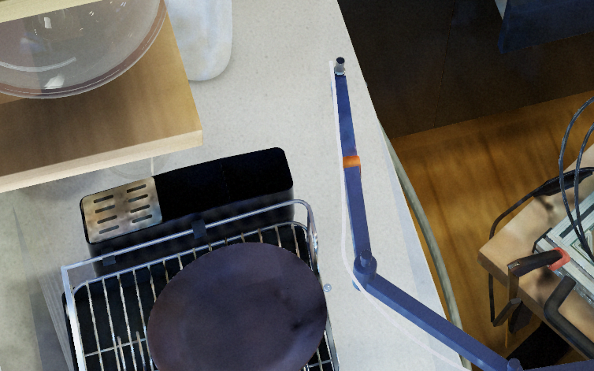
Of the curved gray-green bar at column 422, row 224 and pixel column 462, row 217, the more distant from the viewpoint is pixel column 462, row 217.
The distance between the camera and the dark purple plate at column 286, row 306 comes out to 2.37 m.
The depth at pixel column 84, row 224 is 2.36 m.
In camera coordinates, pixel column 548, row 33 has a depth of 2.91 m.
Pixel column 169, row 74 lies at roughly 2.07 m from the camera.
